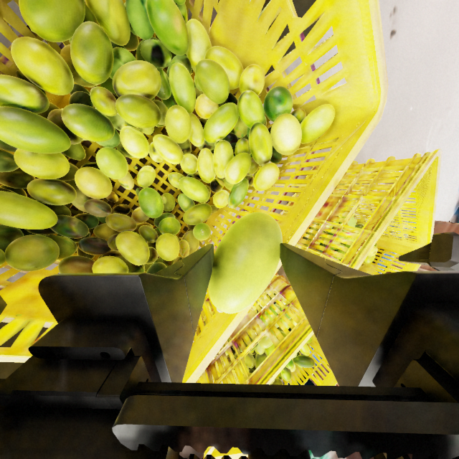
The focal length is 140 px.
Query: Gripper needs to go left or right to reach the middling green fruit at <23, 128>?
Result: I'd say left.
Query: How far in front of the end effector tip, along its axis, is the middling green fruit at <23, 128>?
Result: Still 70 mm.
